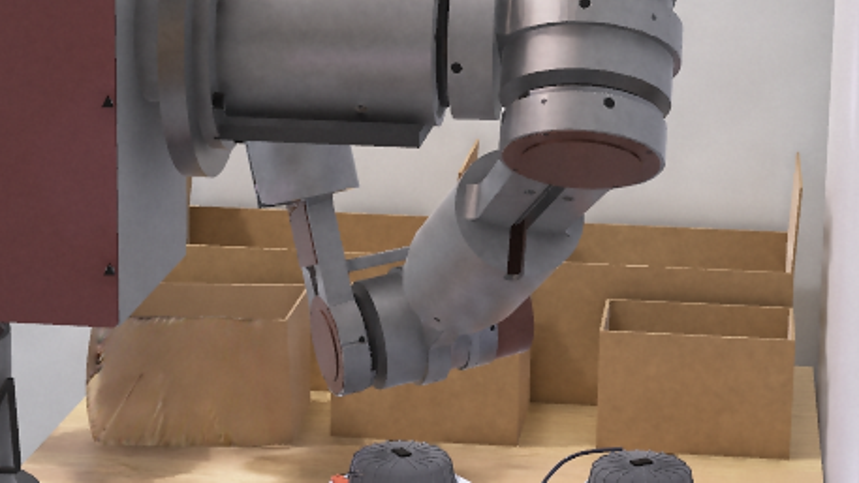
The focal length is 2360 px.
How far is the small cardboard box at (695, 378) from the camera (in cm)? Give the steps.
Actual size ≈ 15.9 cm
Edge pixels: (598, 374), (792, 383)
Apparent size = √((792 - 598)² + (383 - 374)²) = 194 px
Depth = focal length · actual size / apparent size = 2360 · 15.9 / 194 = 193.4 cm
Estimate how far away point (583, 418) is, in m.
2.03
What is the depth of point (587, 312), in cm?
204.5
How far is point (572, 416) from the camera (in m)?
2.04
